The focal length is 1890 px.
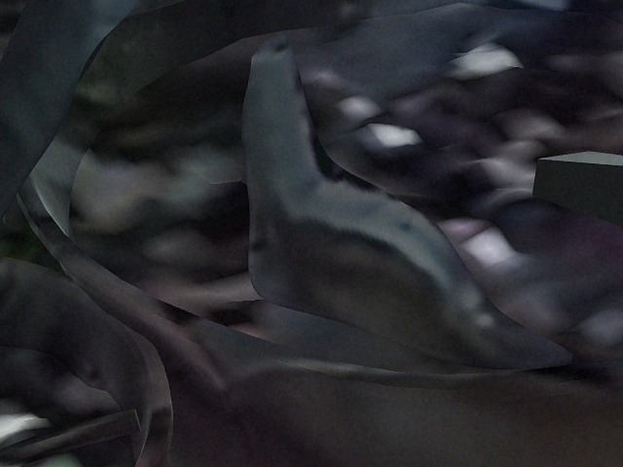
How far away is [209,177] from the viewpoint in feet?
2.678

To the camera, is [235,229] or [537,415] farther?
[235,229]

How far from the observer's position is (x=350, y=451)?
0.661 m

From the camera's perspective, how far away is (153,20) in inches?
34.91

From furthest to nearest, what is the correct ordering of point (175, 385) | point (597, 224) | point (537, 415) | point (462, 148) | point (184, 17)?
1. point (184, 17)
2. point (462, 148)
3. point (597, 224)
4. point (175, 385)
5. point (537, 415)

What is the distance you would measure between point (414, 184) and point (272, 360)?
197mm

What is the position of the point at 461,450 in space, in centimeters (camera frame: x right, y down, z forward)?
(5.1, 7.4, 64.4)

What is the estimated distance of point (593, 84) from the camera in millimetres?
887

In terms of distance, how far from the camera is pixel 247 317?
71.1 centimetres

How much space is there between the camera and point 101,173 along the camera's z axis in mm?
820

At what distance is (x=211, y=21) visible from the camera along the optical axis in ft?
2.992

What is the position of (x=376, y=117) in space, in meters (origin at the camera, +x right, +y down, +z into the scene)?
(0.029, -0.053, 0.858)

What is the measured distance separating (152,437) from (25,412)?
92 millimetres

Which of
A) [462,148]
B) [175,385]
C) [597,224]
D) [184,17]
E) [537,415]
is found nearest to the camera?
[537,415]

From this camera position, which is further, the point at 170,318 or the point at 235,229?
the point at 235,229

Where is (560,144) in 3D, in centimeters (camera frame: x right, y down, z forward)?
(11.0, -3.9, 83.6)

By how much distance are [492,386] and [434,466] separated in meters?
0.054

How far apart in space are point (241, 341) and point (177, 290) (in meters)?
0.101

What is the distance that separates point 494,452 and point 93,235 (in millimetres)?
207

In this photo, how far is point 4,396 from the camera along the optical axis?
709 millimetres

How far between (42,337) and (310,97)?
20.7 cm

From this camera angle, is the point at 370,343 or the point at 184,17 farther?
the point at 184,17

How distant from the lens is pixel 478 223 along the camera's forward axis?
2.542 ft
